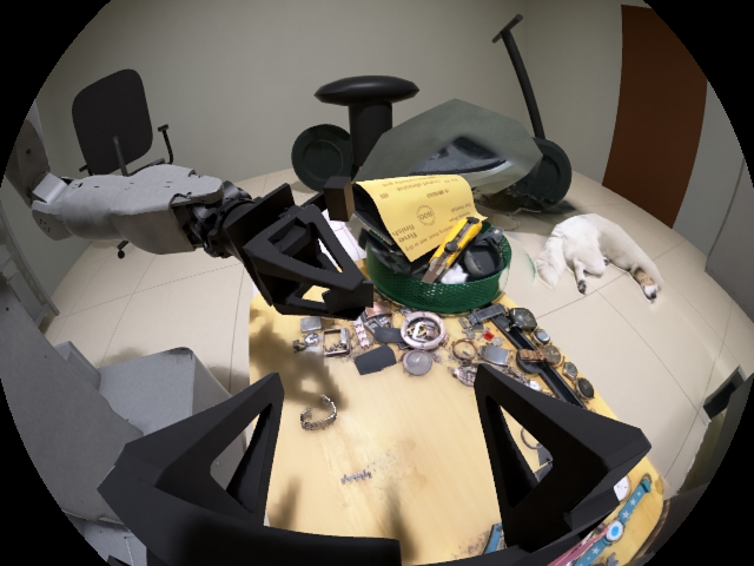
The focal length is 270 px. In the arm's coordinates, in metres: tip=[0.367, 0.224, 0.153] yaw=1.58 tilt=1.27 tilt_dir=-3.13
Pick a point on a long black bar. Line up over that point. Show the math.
Long black bar: pixel (548, 377)
Going straight down, the gripper lands at: (385, 466)
Error right in the picture: about 0.225 m
Error up in the picture: about 0.083 m
Picture right, in the arm's axes = (cos(yaw), sin(yaw)) = (cos(1.58), sin(1.58)) = (-0.009, 1.000)
Picture up, in the arm's axes = (-sin(yaw), cos(yaw)) = (-1.000, -0.009)
Move = error right * picture right + error up * picture up = 0.225 * (-0.009, 1.000) + 0.083 * (-1.000, -0.009) = (-0.085, 0.224) m
Target = tip + move = (0.367, 0.224) + (-0.085, 0.224) = (0.282, 0.448) m
Length of the move = sqrt((-0.085)^2 + 0.224^2) = 0.240 m
Lined up already (within 0.02 m)? 0.240 >= 0.02, so no
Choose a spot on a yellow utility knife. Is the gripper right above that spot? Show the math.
Yellow utility knife: pixel (460, 236)
Going straight down, the gripper lands at: (385, 466)
Error right in the picture: about 0.138 m
Error up in the picture: about 0.319 m
Picture right, in the arm's axes = (cos(yaw), sin(yaw)) = (cos(1.58), sin(1.58)) = (-0.009, 1.000)
Picture up, in the arm's axes = (-sin(yaw), cos(yaw)) = (-1.000, -0.009)
Move = error right * picture right + error up * picture up = 0.138 * (-0.009, 1.000) + 0.319 * (-1.000, -0.009) = (-0.320, 0.135) m
Target = tip + move = (0.367, 0.224) + (-0.320, 0.135) = (0.047, 0.359) m
Length of the move = sqrt((-0.320)^2 + 0.135^2) = 0.347 m
Lined up (within 0.02 m)? 0.347 >= 0.02, so no
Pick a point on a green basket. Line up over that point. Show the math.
Green basket: pixel (382, 275)
Going straight down, the gripper lands at: (385, 466)
Error right in the picture: about 0.006 m
Error up in the picture: about 0.276 m
Picture right, in the arm's axes = (cos(yaw), sin(yaw)) = (cos(1.58), sin(1.58)) = (-0.009, 1.000)
Picture up, in the arm's axes = (-sin(yaw), cos(yaw)) = (-1.000, -0.009)
Move = error right * picture right + error up * picture up = 0.006 * (-0.009, 1.000) + 0.276 * (-1.000, -0.009) = (-0.276, 0.004) m
Target = tip + move = (0.367, 0.224) + (-0.276, 0.004) = (0.091, 0.228) m
Length of the move = sqrt((-0.276)^2 + 0.004^2) = 0.276 m
Lined up already (within 0.02 m)? 0.276 >= 0.02, so no
